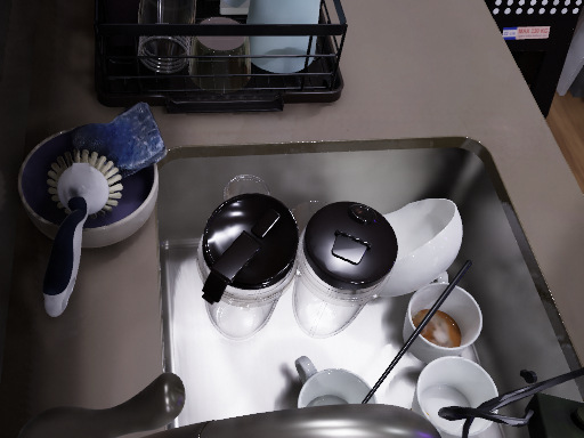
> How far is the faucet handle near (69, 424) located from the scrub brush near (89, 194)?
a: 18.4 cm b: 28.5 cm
b
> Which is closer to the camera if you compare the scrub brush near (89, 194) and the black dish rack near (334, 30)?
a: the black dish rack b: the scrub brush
b
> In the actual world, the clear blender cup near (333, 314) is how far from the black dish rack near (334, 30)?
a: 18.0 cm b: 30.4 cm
b
